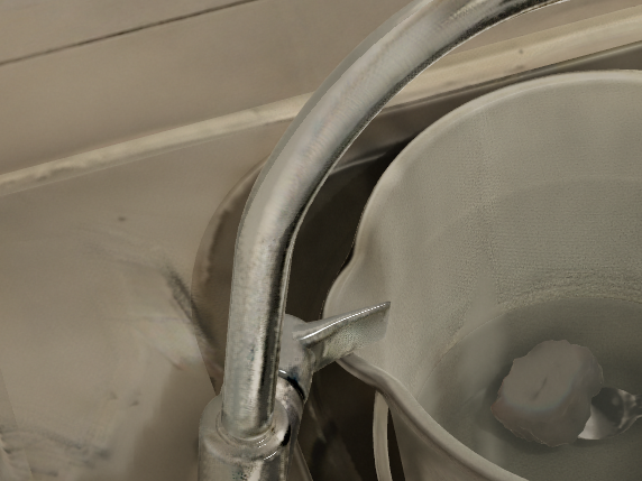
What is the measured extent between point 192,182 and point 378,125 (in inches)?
4.20

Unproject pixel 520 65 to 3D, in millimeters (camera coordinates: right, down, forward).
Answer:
(109, -96, 1094)

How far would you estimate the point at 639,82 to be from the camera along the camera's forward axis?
1054mm

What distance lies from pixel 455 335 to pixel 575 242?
87mm

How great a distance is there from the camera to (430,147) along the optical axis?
103.1cm

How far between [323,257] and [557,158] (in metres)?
0.139

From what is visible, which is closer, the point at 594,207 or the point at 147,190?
the point at 147,190

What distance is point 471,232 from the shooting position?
1.101 meters

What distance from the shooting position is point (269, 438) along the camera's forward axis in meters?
0.833

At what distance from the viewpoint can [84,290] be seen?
39.61 inches

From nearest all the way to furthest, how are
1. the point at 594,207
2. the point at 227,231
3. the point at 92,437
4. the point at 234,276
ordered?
the point at 234,276
the point at 92,437
the point at 227,231
the point at 594,207

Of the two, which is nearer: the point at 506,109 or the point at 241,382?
the point at 241,382

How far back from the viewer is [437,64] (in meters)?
1.087

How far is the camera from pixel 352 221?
1091 millimetres

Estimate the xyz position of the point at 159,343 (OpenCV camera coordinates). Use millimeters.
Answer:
(-80, 51, 988)

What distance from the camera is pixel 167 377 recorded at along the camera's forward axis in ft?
3.203

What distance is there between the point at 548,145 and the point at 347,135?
1.313 ft

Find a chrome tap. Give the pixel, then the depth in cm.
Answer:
(383, 63), 68.4 cm
